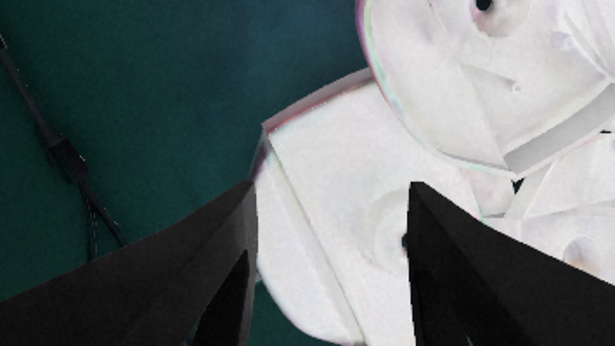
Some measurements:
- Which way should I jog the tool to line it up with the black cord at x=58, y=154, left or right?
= left
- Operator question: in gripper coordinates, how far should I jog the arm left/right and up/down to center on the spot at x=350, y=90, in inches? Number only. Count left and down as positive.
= -0.2, 0.7
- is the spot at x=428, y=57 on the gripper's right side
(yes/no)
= yes
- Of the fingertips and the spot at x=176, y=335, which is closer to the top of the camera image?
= the fingertips
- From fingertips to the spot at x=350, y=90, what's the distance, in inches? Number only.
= 3.8
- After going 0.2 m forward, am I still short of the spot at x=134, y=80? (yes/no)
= no
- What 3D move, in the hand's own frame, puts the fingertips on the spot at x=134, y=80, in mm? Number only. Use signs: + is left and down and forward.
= 77, 26, 120
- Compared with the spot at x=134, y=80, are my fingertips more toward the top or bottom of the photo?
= bottom
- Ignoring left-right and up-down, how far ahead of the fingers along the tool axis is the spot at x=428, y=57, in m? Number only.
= 0.092
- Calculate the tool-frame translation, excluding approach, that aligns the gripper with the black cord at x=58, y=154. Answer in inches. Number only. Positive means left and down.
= 4.1, 1.8
